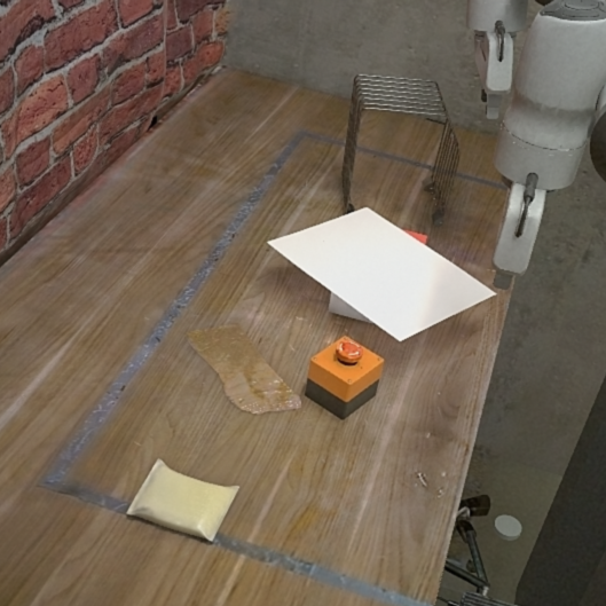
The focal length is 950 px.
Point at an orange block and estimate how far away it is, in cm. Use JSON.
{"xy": [348, 362], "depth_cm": 125.3}
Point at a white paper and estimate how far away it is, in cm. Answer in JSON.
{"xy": [385, 272], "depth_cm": 141.6}
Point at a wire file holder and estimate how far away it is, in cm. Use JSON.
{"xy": [352, 140], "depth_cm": 166.3}
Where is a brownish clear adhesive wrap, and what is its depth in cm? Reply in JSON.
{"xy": [235, 354], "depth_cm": 133.6}
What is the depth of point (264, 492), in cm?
114.4
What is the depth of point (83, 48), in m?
1.47
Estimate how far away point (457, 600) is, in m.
2.15
